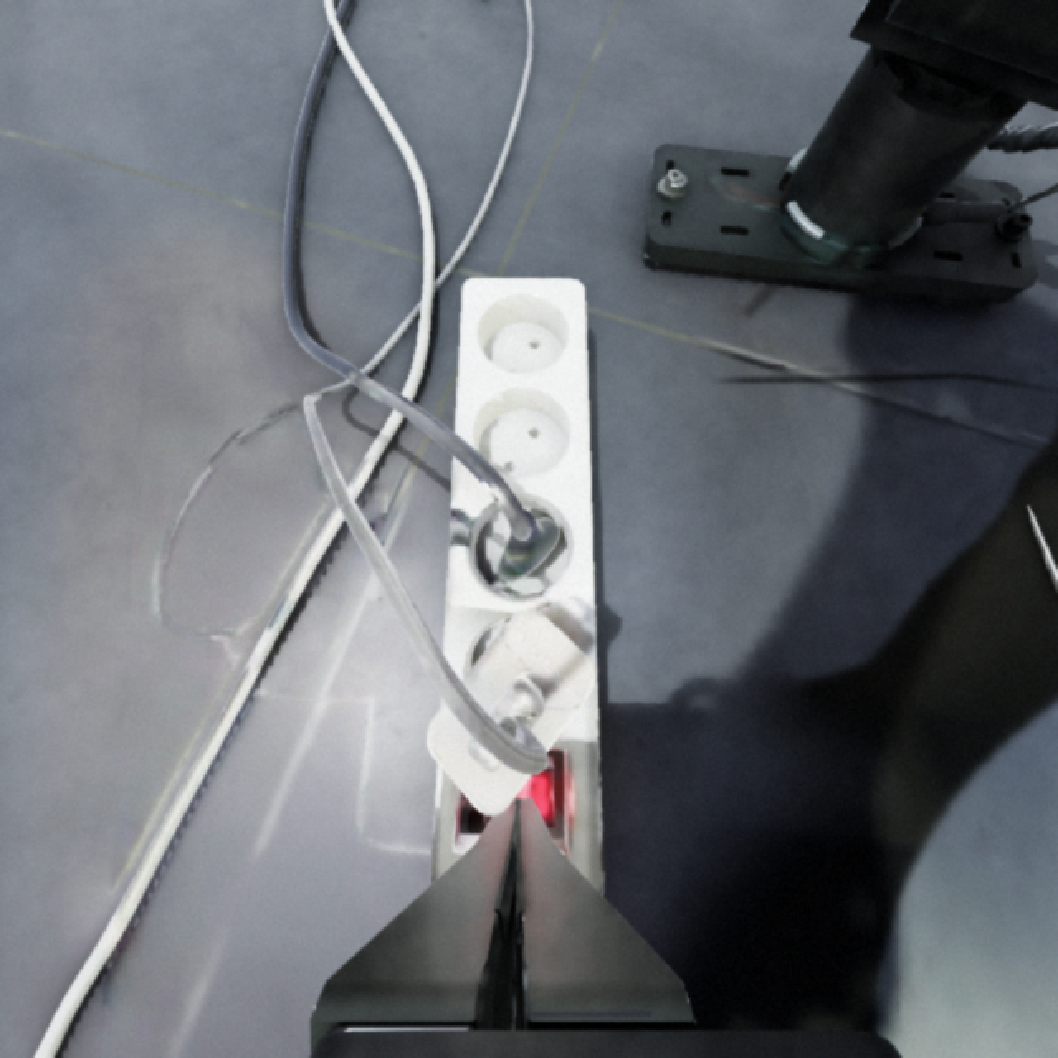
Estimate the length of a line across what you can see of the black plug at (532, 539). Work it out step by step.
Actual size ≈ 2.8 cm
Endpoints: (509, 581), (545, 517)
Size in the image = sqrt((545 - 509)^2 + (581 - 517)^2) = 73 px
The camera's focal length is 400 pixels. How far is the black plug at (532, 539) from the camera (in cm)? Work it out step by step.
Distance from the camera = focal length * actual size / size in the image = 400 * 2.8 / 73 = 15.3 cm
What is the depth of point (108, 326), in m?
0.21
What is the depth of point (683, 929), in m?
0.15
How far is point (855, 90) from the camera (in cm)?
16.4
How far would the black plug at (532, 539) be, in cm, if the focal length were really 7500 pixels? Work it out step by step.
Distance from the camera = focal length * actual size / size in the image = 7500 * 2.8 / 73 = 287.7 cm
